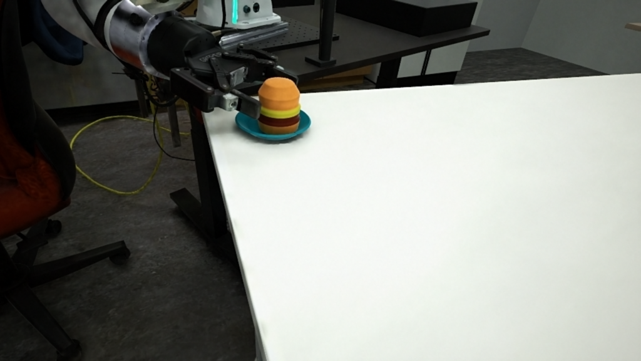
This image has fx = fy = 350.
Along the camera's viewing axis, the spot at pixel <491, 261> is 29.2 centimeters out.
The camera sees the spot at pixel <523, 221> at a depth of 33.9 centimeters.
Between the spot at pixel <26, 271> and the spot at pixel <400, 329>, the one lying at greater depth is the spot at pixel <26, 271>.
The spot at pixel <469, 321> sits 24.3 centimeters from the camera.
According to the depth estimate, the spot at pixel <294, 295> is 24.8 centimeters from the camera.
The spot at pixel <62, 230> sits 132.5 centimeters from the camera.
